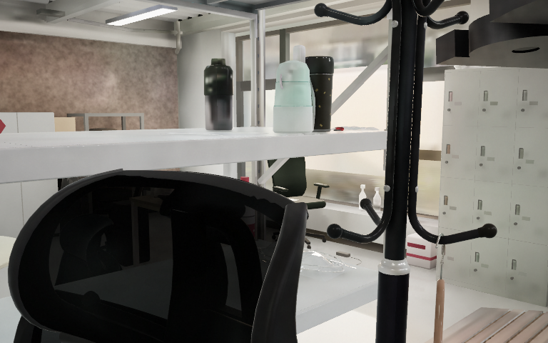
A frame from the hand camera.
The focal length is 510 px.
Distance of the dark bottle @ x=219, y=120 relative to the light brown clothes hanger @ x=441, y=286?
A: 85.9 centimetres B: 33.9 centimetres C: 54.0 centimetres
A
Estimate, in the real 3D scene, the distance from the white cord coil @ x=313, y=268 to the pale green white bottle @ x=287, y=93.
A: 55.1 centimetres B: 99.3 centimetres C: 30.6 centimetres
A
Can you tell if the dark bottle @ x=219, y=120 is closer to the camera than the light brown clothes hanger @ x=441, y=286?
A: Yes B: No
B
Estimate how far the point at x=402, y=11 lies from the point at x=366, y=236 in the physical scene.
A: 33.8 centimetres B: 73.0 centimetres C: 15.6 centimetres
A
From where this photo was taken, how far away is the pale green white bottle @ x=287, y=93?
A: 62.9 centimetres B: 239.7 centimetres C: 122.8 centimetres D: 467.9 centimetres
C
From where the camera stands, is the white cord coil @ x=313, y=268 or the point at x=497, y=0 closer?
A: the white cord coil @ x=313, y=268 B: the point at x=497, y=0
B
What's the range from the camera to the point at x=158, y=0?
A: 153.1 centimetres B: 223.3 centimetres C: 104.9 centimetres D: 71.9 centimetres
A
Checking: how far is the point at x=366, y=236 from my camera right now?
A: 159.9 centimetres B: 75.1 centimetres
B
